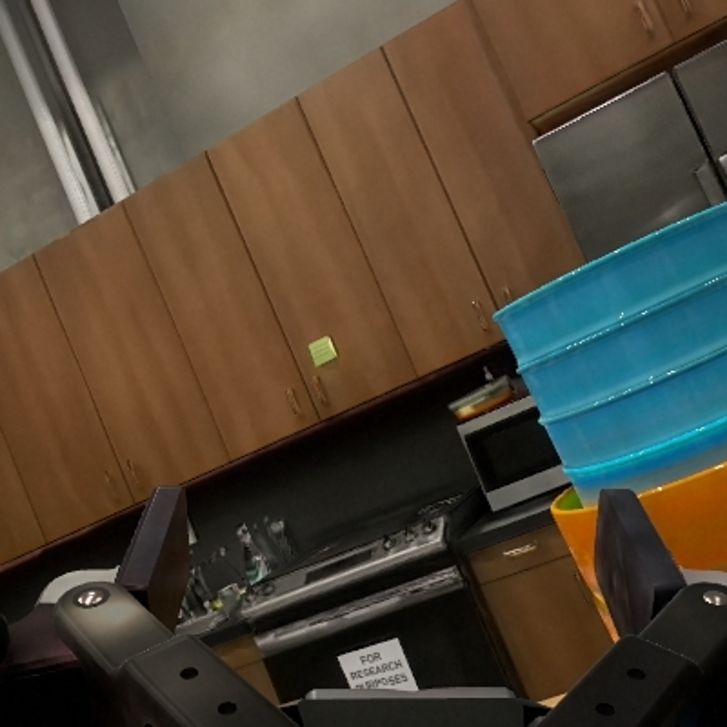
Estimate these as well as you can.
Q1. how far to the point at column 593, row 502 from gripper tips in each direction
No need to be exact.
A1. Expressed in the hand's own frame, the displacement to the point at column 593, row 502 is 2 inches to the right, 1 inch down and 2 inches forward.

Q2. How far left/right must the TCP travel to sit in line with the point at column 711, row 253? No need to be exact.
A2. The sideways correction needed to align the end effector with the point at column 711, row 253 is 3 inches to the right.

Q3. Is the light blue cup located at column 646, row 282 leftwards compared to the claw? (Y/N)
A3. N

Q4. Could you estimate how far the point at column 649, row 393 is from the fingertips of the gripper? No need to be exact.
A4. The straight-line distance between the gripper tips and the point at column 649, row 393 is 3 inches.

